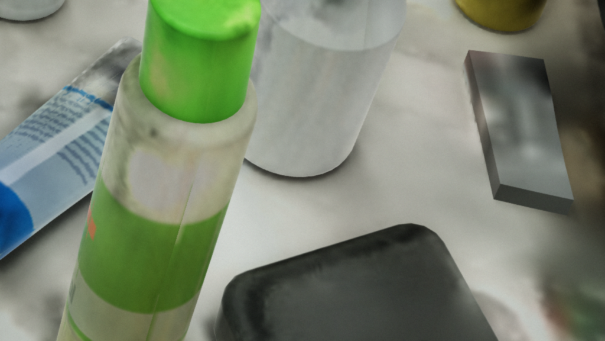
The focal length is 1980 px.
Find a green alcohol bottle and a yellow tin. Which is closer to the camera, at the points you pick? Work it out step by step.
Green alcohol bottle: pixel (137, 244), depth: about 42.6 cm
Yellow tin: pixel (472, 11), depth: about 58.8 cm
Compare the depths: 42.6 < 58.8
Closer to the camera: green alcohol bottle
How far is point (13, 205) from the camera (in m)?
0.486
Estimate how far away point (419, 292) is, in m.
0.493
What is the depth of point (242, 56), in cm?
39.1
